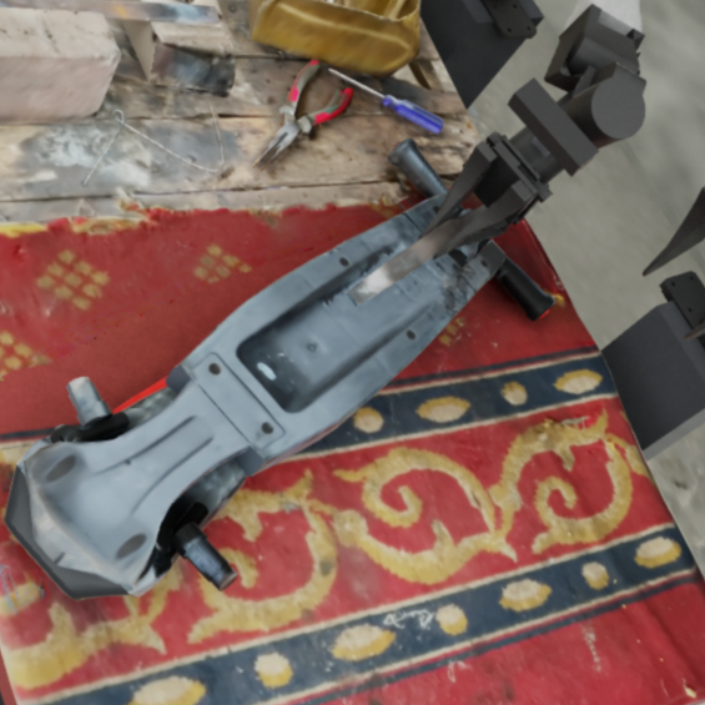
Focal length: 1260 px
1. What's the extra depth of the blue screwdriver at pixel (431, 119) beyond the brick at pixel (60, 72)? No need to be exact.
Around 0.3 m deeper.
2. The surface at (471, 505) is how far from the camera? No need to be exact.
It's roughly 1.3 m from the lens.
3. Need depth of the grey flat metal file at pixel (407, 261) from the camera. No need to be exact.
1.2 m, roughly.
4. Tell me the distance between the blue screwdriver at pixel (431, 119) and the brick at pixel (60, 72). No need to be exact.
About 0.5 m.
